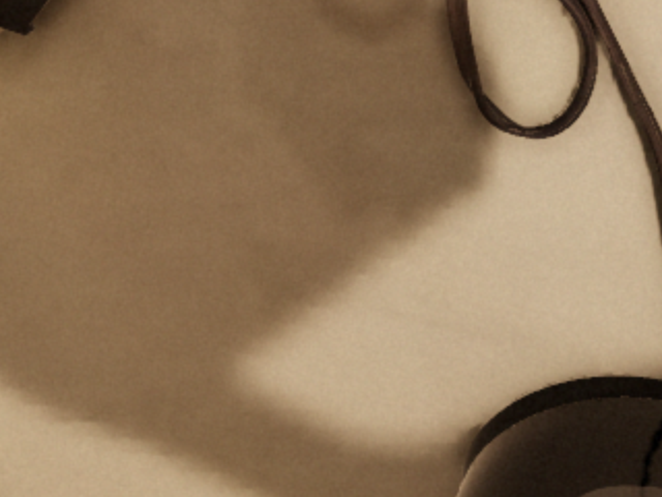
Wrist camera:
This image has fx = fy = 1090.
How much distance separates the camera from the point at column 590, row 392?
[A] 39 inches
[B] 4 inches
[C] 8 inches
[D] 18 inches
[D]
how far apart the point at column 514, row 272 and the point at column 92, row 305
[A] 4 inches
[B] 7 inches
[C] 2 inches
[B]
What's the camera depth reading for the point at column 92, row 305?
[A] 19 inches
[B] 28 inches
[C] 13 inches
[A]
The point at column 205, row 179 and the point at column 63, row 139: distance?
[A] 2 inches
[B] 8 inches
[C] 4 inches
[D] 1 inch
[A]
Find the distance between the point at column 205, row 179 and the camera.
[A] 10 inches
[B] 17 inches
[B]
